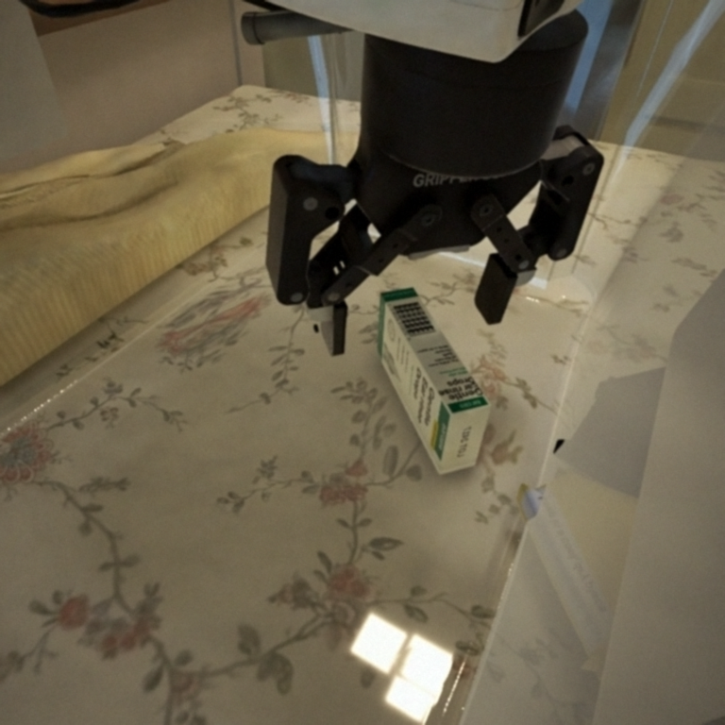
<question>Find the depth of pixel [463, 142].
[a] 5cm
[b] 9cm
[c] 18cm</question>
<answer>[c]</answer>
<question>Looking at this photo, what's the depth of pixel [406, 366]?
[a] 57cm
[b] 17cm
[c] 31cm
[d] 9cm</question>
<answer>[c]</answer>
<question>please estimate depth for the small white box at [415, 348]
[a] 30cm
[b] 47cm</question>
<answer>[a]</answer>
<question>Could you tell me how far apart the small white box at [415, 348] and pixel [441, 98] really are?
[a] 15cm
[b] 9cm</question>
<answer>[a]</answer>
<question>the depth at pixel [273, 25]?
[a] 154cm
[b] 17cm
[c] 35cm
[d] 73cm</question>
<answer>[b]</answer>
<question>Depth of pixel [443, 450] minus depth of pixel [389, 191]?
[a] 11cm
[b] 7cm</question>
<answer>[b]</answer>
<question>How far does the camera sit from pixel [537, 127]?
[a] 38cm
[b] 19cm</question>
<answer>[b]</answer>
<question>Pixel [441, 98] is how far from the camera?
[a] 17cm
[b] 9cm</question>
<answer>[a]</answer>
